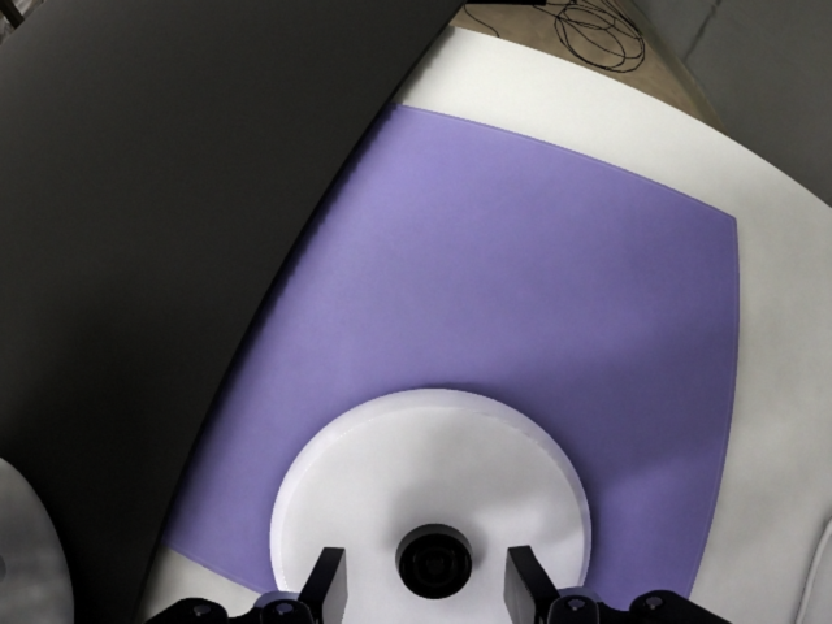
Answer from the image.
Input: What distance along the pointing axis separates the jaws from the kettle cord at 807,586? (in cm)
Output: Around 2.1 cm to go.
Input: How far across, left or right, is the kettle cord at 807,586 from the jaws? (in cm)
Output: Around 23.0 cm right.
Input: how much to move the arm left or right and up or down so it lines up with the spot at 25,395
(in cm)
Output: I'd say 22.4 cm left and 4.3 cm up.
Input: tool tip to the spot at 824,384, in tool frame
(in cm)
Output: 25.6 cm right, 4.6 cm up and 5.1 cm forward in the gripper frame.
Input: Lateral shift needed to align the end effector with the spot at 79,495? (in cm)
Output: 17.1 cm left or so.
